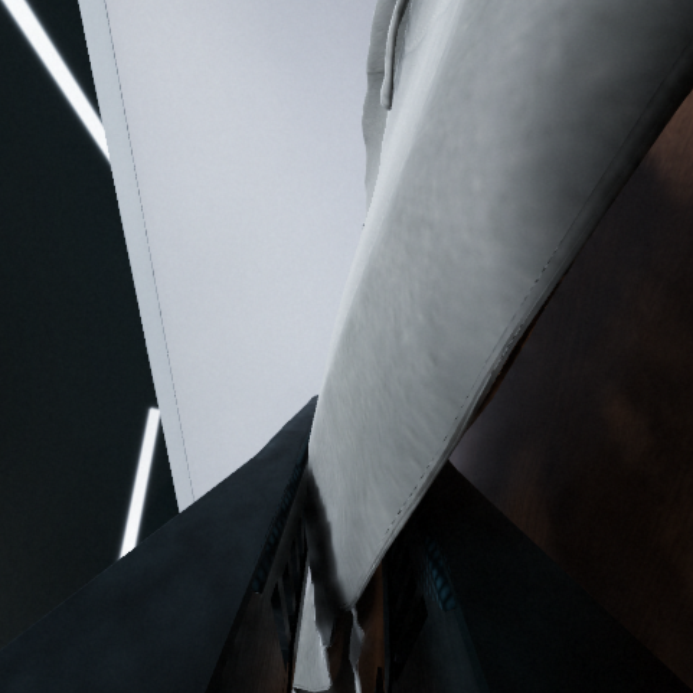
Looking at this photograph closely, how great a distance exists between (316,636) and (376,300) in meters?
0.110

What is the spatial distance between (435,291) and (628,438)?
0.537ft

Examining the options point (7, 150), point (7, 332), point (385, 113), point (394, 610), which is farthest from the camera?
point (7, 332)

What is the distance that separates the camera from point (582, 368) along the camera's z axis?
162 mm

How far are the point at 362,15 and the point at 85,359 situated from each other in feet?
1.894

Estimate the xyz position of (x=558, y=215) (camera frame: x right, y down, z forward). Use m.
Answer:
(0.010, -0.006, 0.016)

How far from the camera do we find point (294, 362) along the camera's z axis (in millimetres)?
430

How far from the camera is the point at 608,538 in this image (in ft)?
0.481

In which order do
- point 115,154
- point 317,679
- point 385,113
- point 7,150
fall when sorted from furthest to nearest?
point 7,150, point 115,154, point 385,113, point 317,679

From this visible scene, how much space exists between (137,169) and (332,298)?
0.264 meters

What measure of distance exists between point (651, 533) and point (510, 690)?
15.2cm

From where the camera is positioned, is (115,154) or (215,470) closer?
(115,154)

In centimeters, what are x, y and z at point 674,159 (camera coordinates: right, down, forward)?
(12.0, -6.9, 11.6)

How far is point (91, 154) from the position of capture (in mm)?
409

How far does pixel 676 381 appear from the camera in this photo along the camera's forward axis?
0.380ft

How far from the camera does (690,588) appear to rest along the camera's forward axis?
111 millimetres

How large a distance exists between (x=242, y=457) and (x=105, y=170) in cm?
43.1

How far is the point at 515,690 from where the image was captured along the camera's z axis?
0.026m

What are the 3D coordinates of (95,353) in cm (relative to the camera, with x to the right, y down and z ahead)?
(-38.8, 1.0, 49.3)

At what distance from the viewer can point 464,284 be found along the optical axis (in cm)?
2.2

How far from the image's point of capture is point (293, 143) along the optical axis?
1.149 feet

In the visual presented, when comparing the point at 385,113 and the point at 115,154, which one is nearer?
the point at 385,113

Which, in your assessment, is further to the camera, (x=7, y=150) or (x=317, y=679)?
(x=7, y=150)
